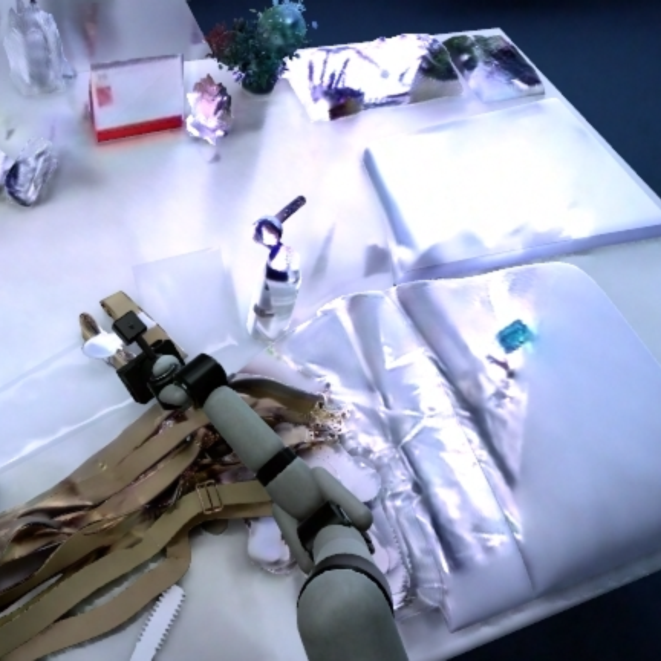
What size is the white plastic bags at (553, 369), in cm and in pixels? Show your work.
Actual size ≈ 54.9 cm
Endpoints: (504, 269), (645, 553)
Size in the image = √((645 - 504)² + (553 - 269)²) = 317 px
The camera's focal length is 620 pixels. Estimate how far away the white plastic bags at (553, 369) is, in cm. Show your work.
Depth = focal length × actual size / size in the image = 620 × 54.9 / 317 = 107.4 cm
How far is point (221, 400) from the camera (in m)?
0.867
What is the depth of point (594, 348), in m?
1.142
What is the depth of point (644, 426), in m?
1.063
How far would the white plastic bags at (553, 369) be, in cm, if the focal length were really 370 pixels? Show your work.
Depth = focal length × actual size / size in the image = 370 × 54.9 / 317 = 64.1 cm
